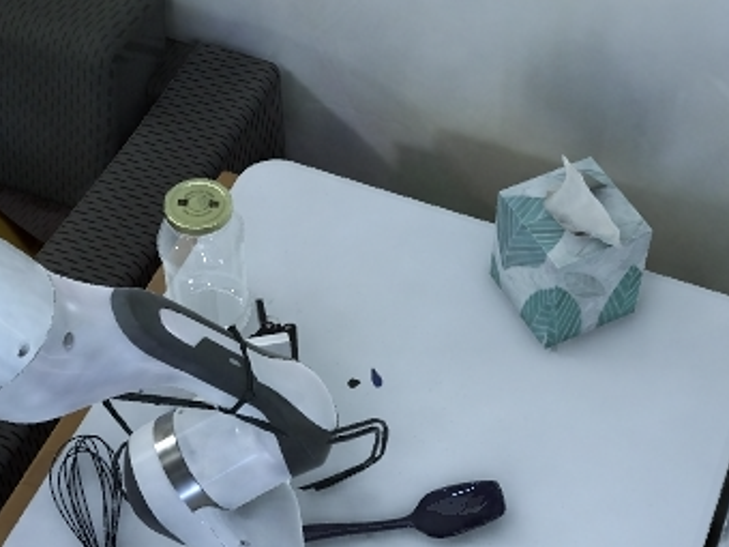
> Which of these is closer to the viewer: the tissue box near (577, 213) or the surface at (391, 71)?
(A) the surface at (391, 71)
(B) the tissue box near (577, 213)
(B) the tissue box near (577, 213)
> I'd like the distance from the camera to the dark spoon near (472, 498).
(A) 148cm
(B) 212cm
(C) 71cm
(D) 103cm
(A) 148cm
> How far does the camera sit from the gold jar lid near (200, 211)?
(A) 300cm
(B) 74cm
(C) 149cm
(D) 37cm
(C) 149cm
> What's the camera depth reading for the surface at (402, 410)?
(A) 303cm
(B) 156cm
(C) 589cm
(B) 156cm
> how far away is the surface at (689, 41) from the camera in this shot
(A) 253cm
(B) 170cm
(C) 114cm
(B) 170cm
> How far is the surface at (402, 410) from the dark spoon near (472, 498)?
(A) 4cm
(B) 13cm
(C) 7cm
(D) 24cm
(B) 13cm
